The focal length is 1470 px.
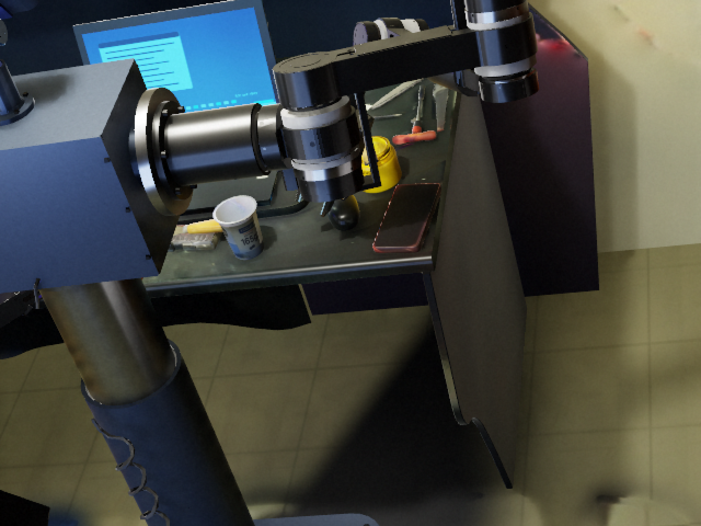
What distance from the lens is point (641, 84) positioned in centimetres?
313.1

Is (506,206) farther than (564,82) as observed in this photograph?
Yes

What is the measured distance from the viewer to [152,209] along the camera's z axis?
192.9 centimetres

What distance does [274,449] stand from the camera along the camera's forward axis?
3.204m

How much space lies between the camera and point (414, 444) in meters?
3.114

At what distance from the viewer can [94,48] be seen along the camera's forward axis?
107.34 inches

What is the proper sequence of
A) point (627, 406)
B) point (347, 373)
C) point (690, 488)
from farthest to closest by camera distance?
point (347, 373) → point (627, 406) → point (690, 488)

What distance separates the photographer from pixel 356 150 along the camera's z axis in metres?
1.848

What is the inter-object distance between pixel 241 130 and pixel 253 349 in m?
1.692

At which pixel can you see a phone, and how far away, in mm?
(413, 210), 2459 mm

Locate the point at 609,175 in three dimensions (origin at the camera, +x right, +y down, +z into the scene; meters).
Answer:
(0.582, -0.196, 3.298)

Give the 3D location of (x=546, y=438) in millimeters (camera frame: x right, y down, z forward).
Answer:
(404, 364, 3034)

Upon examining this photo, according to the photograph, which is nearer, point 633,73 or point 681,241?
point 633,73

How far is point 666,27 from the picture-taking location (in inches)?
119.42

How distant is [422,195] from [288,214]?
242 millimetres

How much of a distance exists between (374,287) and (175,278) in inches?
39.57

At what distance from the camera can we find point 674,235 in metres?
3.380

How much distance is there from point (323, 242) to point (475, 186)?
1.636ft
